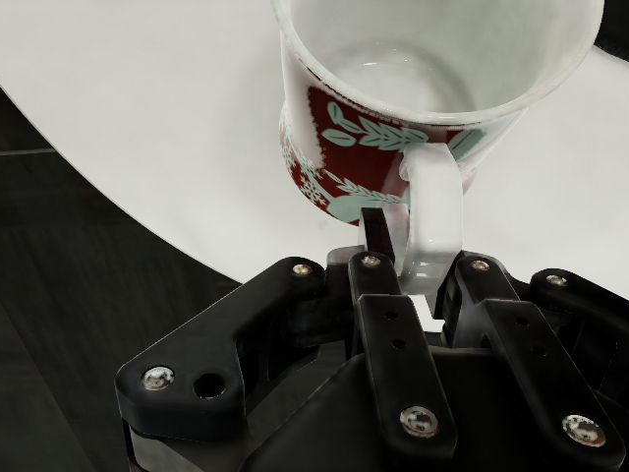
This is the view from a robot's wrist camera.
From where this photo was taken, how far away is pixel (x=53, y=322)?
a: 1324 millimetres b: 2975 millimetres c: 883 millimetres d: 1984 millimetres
a
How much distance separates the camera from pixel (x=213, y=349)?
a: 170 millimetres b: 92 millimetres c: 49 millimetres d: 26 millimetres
b
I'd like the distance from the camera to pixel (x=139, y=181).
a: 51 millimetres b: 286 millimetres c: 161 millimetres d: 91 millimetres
b
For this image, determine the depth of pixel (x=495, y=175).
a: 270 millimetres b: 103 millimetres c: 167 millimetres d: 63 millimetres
a
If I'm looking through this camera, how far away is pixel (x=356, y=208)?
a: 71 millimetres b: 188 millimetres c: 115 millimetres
b
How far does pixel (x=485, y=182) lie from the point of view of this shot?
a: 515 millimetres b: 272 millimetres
b
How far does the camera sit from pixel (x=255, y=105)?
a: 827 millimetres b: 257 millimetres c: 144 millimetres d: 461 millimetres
b
